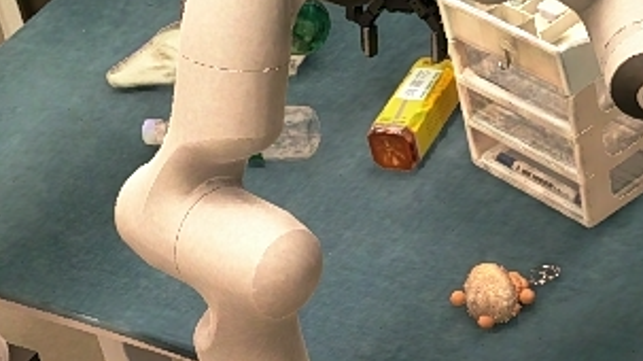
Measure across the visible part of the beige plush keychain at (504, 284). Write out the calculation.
True size ~ 6.8 cm
Opposite edges: (481, 263), (525, 303)
Size in pixels = sqrt((525 - 481)**2 + (303 - 263)**2) = 59 px
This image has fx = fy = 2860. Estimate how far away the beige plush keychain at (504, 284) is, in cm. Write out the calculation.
Depth = focal length * true size / size in pixels = 2860 * 6.8 / 59 = 329.6 cm
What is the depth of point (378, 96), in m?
3.606
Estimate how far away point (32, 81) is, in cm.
382.6
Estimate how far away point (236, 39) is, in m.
2.738
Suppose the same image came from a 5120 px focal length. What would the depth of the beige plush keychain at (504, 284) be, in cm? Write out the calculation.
Depth = focal length * true size / size in pixels = 5120 * 6.8 / 59 = 590.1 cm
